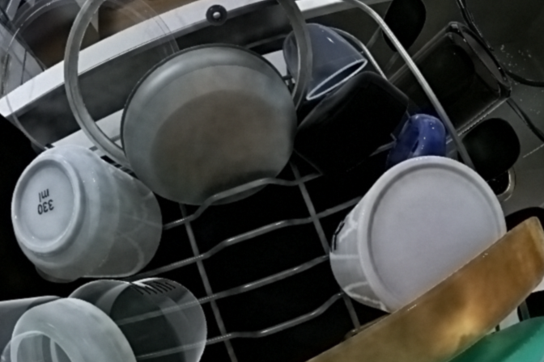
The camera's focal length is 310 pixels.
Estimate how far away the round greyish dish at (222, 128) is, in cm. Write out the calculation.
Actual size ≈ 10.9 cm
Edge pixels: (123, 152), (289, 91)
Size in the image = sqrt((289 - 123)^2 + (152 - 91)^2) = 177 px
Depth = focal length * actual size / size in the image = 310 * 10.9 / 177 = 19.1 cm
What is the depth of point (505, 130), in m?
0.152
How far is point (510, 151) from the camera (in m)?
0.152
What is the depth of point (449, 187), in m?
0.135
